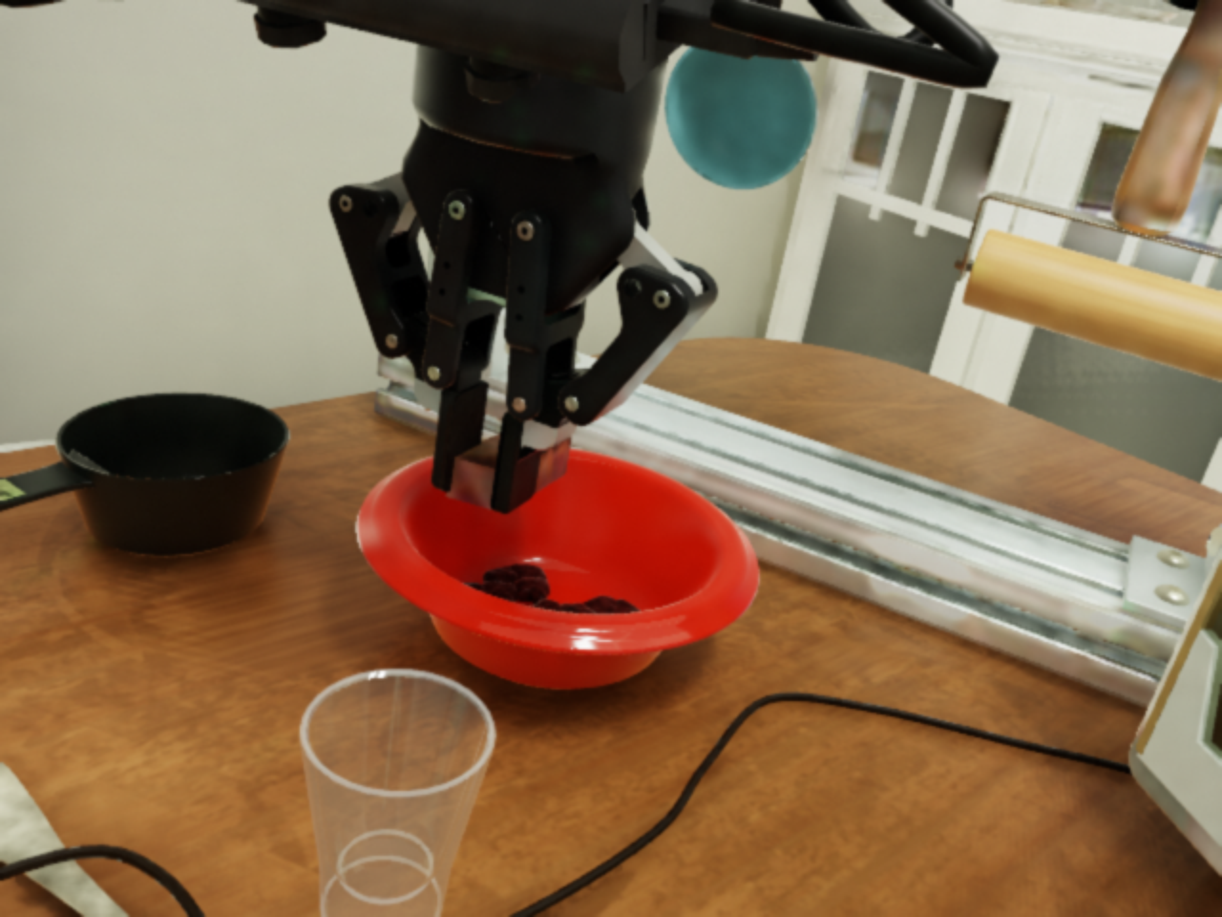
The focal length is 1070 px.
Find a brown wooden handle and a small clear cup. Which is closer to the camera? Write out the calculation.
Brown wooden handle: pixel (1154, 161), depth ≈ 39.8 cm
Small clear cup: pixel (415, 751), depth ≈ 28.9 cm
Comparison: 28.9 < 39.8
Closer: small clear cup
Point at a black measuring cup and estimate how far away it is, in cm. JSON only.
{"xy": [220, 430], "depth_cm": 47.6}
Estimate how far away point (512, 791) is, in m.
0.336
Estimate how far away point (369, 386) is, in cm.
204.9
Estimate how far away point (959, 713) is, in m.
0.415
